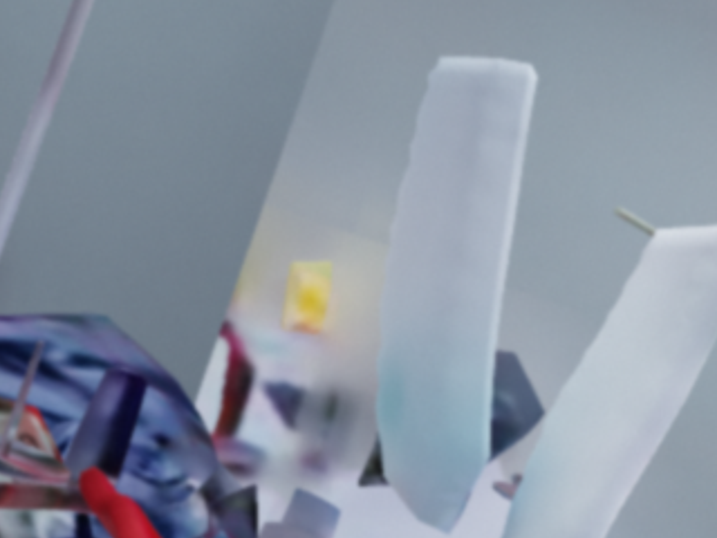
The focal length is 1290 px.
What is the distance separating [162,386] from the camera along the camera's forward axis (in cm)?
198.1

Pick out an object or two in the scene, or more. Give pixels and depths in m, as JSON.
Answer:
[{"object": "navy thread cone", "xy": [110, 438], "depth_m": 1.138}]

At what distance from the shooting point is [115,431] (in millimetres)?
1141

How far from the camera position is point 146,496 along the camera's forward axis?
1.787m

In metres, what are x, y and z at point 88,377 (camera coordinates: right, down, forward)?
(-0.395, 0.160, 1.932)

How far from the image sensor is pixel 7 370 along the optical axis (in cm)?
190.6

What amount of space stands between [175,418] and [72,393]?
0.150 m

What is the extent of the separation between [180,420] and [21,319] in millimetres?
313

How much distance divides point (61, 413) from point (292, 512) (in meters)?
1.267

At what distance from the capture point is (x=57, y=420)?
1.834 metres

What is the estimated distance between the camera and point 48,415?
72.37 inches

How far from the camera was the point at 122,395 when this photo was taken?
3.757 ft

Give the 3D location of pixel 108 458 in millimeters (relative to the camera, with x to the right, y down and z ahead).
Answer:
(-216, 165, 1138)

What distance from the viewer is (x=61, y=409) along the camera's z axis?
1860 mm

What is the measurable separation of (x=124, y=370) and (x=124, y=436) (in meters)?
0.057
